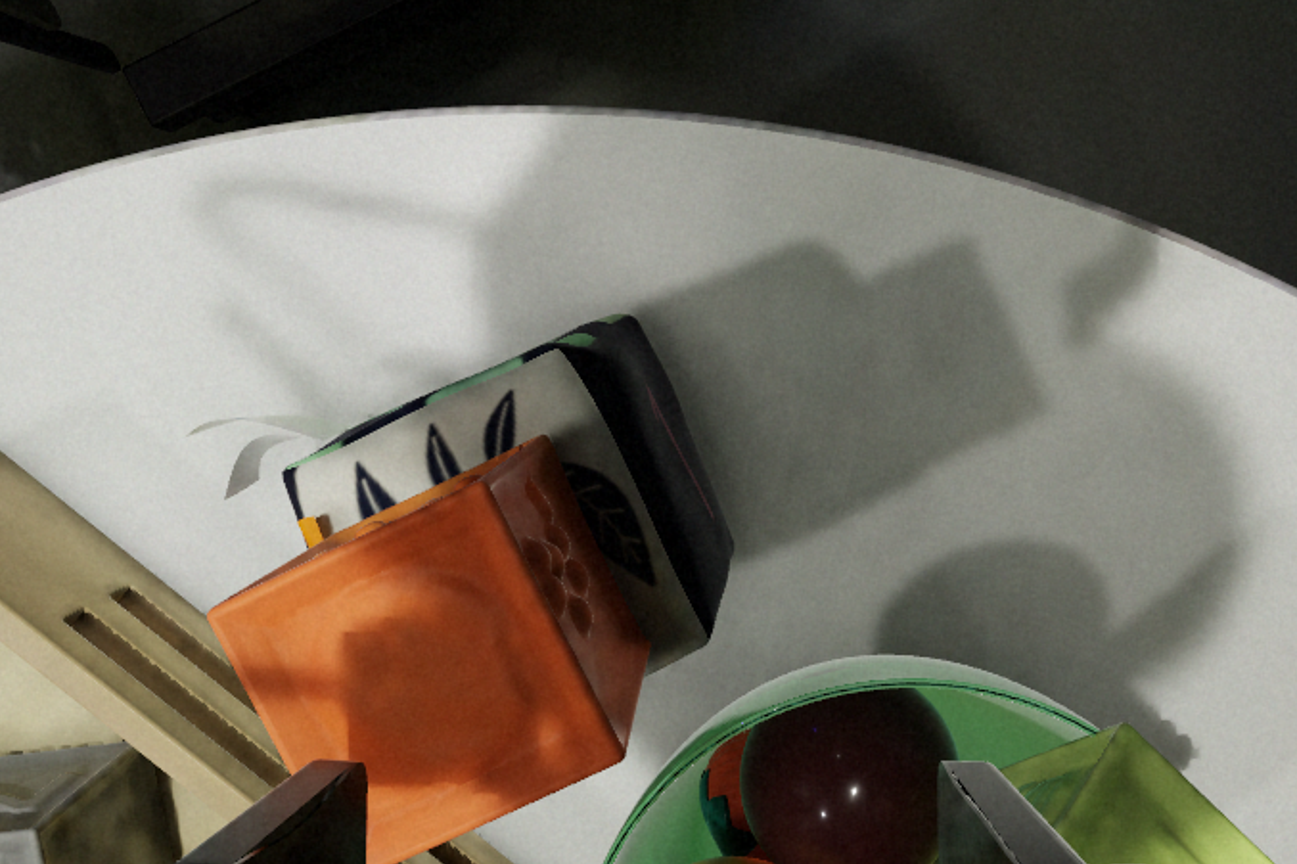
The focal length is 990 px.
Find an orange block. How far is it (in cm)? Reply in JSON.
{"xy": [495, 679], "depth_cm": 16.8}
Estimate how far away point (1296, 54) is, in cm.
97.5
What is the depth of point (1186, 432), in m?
0.29
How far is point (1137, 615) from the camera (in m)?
0.30
